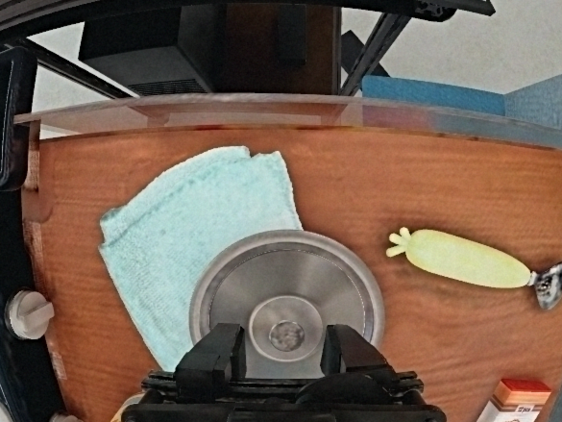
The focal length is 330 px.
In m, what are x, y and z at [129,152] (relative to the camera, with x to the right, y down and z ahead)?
(-0.081, -0.031, 0.160)

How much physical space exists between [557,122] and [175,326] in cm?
39.8

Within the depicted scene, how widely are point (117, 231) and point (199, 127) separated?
7.0cm

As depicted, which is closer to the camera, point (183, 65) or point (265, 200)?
point (265, 200)

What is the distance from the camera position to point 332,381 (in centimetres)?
8.7

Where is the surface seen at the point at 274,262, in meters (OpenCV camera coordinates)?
(-0.003, 0.025, 0.155)

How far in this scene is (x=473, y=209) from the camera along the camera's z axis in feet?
0.52

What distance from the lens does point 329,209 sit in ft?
0.52

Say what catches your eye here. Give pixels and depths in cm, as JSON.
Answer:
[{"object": "yellow green handled utensil", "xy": [549, 288], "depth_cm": 14.6}]

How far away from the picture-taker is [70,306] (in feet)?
0.55

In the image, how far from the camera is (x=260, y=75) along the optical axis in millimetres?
659

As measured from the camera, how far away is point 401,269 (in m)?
0.16

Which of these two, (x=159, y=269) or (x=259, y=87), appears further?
(x=259, y=87)

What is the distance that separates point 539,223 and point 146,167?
232 mm

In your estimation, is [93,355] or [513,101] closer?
[93,355]

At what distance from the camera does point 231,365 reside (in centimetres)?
10.7

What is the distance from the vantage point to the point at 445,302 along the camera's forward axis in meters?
0.16

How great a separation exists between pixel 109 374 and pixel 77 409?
0.06m
